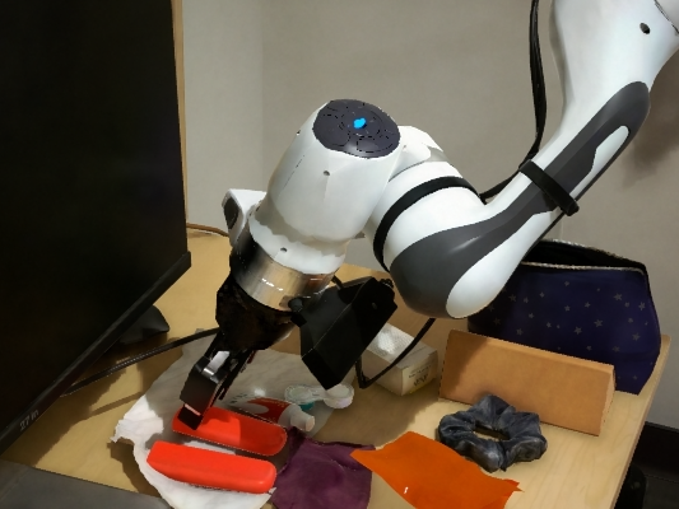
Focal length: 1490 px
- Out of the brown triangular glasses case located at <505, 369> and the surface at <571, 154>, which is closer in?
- The surface at <571, 154>.
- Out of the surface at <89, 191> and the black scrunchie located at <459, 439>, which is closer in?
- The surface at <89, 191>.
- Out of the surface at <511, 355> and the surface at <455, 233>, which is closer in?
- The surface at <455, 233>.
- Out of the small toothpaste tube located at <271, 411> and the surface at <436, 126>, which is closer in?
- The small toothpaste tube located at <271, 411>.
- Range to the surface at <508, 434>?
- 1.39 metres.
